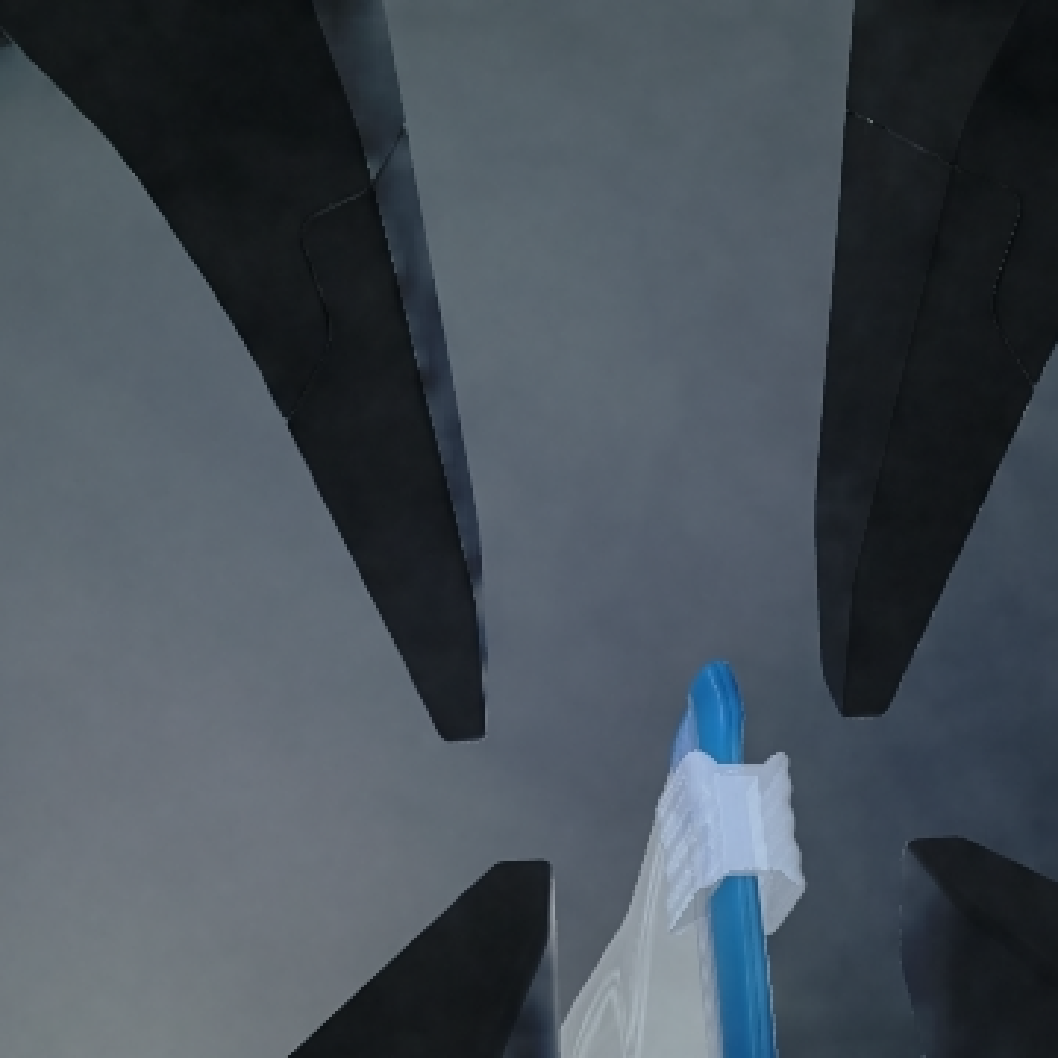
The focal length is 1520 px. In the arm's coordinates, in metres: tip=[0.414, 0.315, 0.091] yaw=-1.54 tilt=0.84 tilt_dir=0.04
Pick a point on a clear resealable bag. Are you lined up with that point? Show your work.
Clear resealable bag: at (706, 900)
Going straight down, the gripper lands at: (715, 1003)
Offset right in the picture: about 0.000 m
Offset up in the picture: about 0.009 m
Picture right, in the arm's axes = (cos(yaw), sin(yaw)) = (cos(-1.54), sin(-1.54)) = (0.031, -1.000)
Picture up, in the arm's axes = (-sin(yaw), cos(yaw)) = (1.000, 0.031)
Move = offset right * picture right + offset up * picture up = 0.000 * (0.031, -1.000) + 0.009 * (1.000, 0.031) = (0.009, 0.000) m
Target = tip + move = (0.414, 0.315) + (0.009, 0.000) = (0.423, 0.315) m
Length of the move = sqrt(0.009^2 + 0.000^2) = 0.009 m
Lined up (within 0.02 m)? 0.009 < 0.02, so yes
